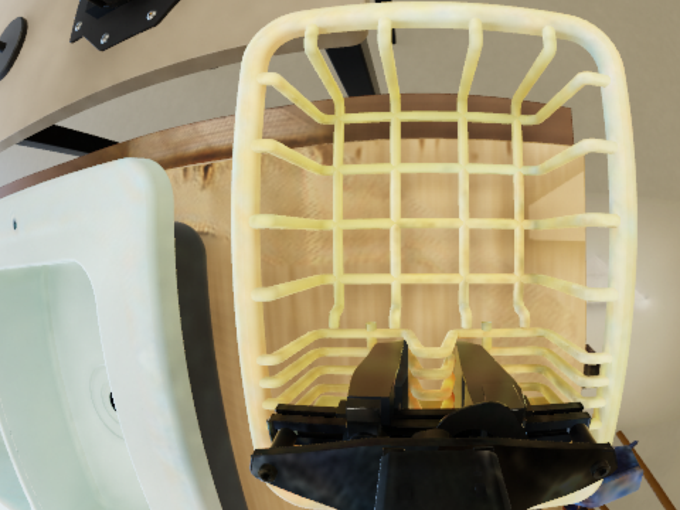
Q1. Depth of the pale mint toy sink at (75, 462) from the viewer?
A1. 189 mm

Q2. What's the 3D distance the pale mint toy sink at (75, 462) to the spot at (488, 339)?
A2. 271 mm

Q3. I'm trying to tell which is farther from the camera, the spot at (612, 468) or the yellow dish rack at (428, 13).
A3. the yellow dish rack at (428, 13)

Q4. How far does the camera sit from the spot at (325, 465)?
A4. 86 mm

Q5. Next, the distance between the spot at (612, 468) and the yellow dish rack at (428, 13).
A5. 150 mm

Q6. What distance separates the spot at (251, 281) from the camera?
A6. 119 mm

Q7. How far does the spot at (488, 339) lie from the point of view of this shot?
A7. 141 mm

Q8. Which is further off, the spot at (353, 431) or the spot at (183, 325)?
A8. the spot at (183, 325)

